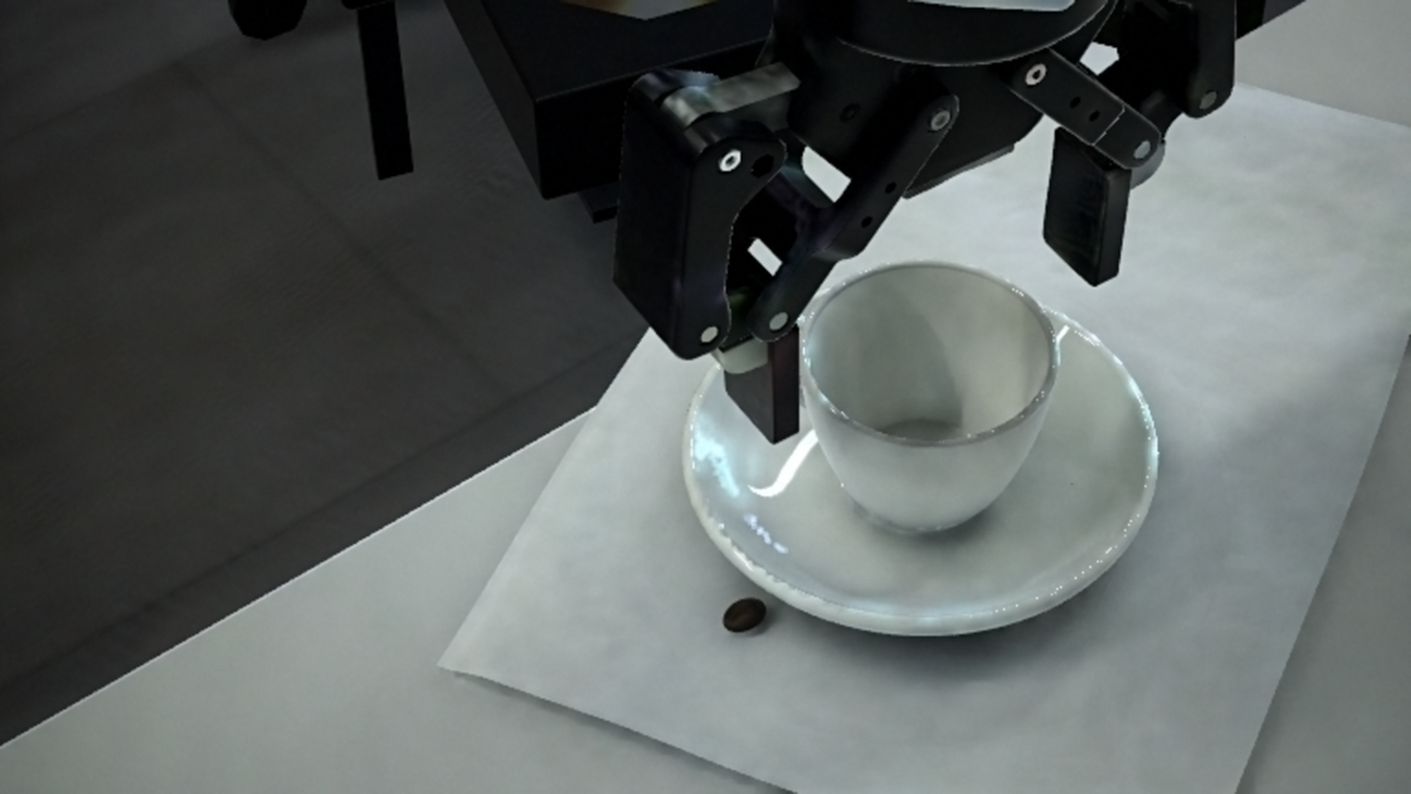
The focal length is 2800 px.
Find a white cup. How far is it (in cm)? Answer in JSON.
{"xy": [945, 432], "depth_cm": 71.5}
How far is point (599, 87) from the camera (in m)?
1.833
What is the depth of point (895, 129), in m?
0.585
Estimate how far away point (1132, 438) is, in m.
0.703
